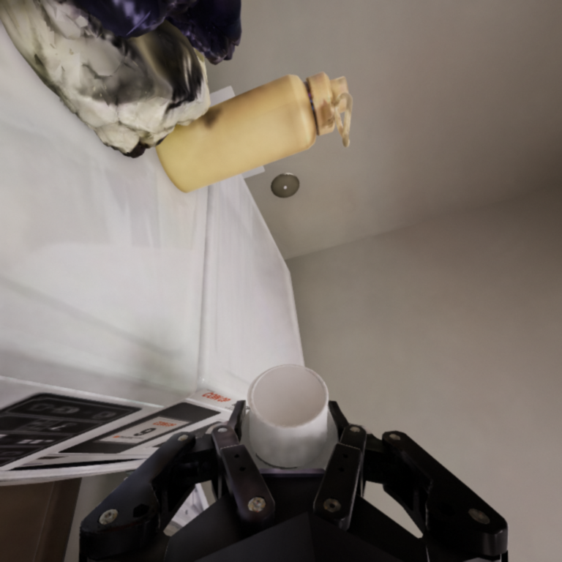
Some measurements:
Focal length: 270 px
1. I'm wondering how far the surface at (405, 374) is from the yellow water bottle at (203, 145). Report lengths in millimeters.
979
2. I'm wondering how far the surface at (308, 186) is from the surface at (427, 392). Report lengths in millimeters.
845
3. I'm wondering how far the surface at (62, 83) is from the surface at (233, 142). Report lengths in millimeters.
172
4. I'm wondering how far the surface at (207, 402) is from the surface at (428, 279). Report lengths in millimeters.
1043
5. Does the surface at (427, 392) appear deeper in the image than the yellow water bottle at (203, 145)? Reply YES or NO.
YES.
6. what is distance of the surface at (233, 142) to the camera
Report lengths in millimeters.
346
